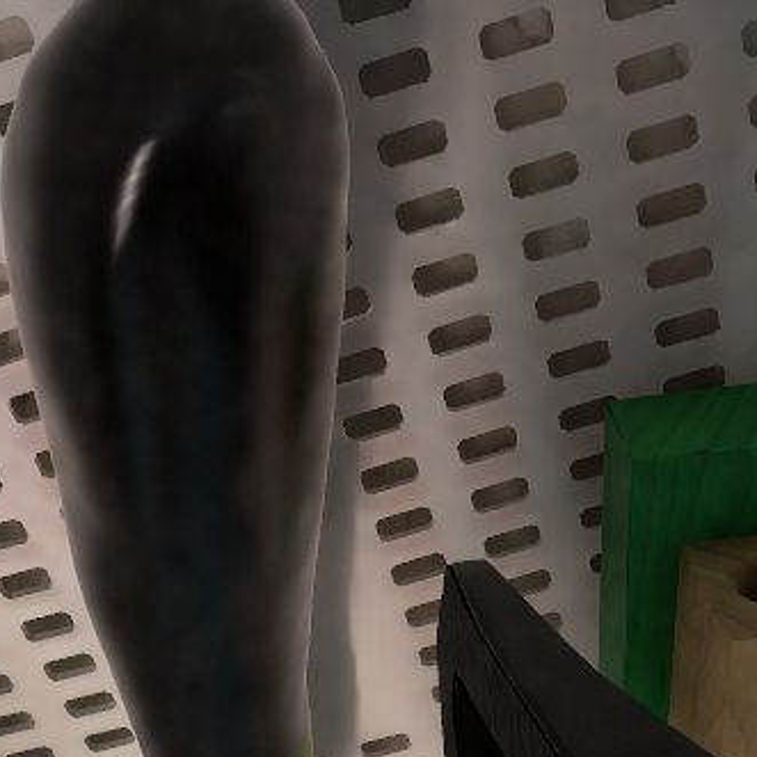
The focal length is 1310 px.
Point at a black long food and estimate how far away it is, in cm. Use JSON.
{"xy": [170, 154], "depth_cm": 12.9}
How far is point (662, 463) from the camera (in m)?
0.189
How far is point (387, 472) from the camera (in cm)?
21.6
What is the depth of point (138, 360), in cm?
14.7
